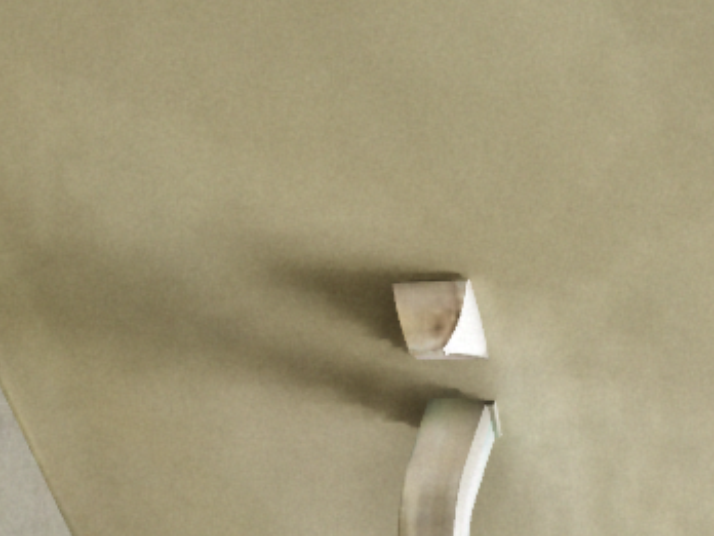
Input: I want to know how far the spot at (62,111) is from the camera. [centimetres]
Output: 16.8 cm or so.
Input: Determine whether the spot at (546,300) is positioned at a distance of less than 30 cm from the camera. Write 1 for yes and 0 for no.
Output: 1
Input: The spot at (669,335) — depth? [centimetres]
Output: It's roughly 15.5 cm from the lens.
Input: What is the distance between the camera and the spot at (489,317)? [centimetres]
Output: It's 16.3 cm away.
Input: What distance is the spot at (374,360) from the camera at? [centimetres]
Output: Approximately 17.5 cm.
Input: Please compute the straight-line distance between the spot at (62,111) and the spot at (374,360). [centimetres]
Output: Close to 6.3 cm.
